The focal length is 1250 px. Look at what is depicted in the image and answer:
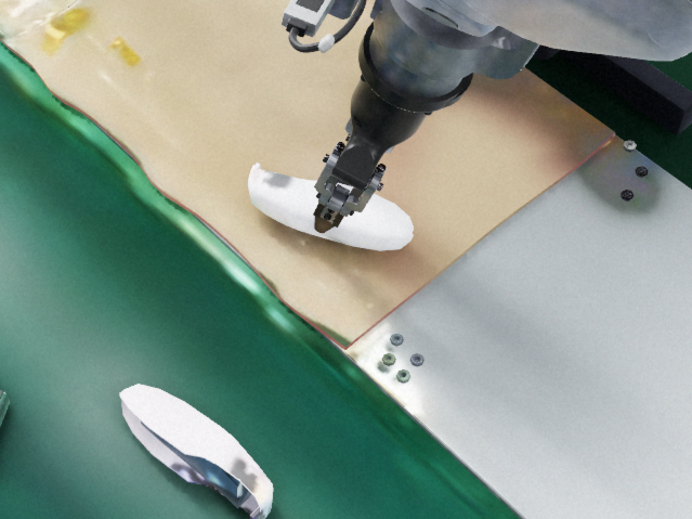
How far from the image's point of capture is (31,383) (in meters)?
0.893

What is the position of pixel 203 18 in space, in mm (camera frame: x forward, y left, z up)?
(1090, 125, 209)

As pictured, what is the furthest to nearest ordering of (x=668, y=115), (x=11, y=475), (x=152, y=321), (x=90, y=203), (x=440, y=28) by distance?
1. (x=668, y=115)
2. (x=90, y=203)
3. (x=152, y=321)
4. (x=11, y=475)
5. (x=440, y=28)

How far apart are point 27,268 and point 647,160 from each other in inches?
19.40

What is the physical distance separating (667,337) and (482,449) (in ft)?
0.542

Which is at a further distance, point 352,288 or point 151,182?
point 151,182

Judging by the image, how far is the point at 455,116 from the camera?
102.4cm

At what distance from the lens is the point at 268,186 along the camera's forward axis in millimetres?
925

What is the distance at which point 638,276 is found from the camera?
0.939 m

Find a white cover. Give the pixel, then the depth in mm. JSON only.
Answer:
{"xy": [182, 445], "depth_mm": 823}

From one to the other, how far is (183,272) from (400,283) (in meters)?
0.164

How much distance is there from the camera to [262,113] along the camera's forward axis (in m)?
1.027

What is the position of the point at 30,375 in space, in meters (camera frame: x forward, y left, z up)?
(0.897, 0.226, -0.083)

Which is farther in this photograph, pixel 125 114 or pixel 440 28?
pixel 125 114

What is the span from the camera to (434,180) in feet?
3.235

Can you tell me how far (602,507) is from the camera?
833mm

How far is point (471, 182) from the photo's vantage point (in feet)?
3.231

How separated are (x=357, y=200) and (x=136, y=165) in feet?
0.801
